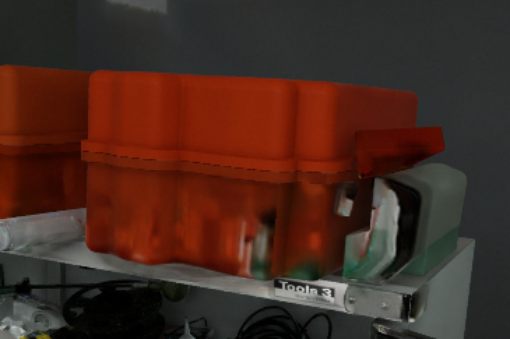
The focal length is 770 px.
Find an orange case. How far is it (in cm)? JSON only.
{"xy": [148, 193], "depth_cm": 95.7}
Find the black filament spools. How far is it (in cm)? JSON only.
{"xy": [126, 318], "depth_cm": 147.0}
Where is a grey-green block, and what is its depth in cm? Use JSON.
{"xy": [438, 193], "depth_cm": 100.3}
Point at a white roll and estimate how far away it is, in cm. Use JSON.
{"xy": [48, 226], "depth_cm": 105.3}
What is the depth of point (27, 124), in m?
1.053
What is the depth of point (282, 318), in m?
1.511
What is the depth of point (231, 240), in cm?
93.5
